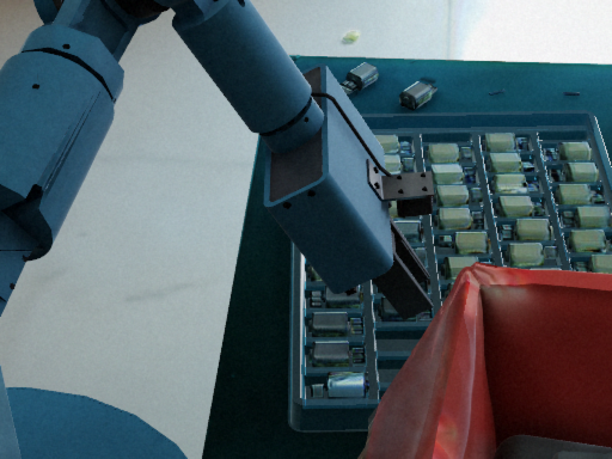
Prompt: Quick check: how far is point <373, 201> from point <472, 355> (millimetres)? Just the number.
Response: 252

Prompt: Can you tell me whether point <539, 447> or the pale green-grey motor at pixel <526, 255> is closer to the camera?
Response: point <539, 447>

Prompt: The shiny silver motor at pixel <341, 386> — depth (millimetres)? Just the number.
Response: 855

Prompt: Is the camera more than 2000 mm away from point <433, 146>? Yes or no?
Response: no

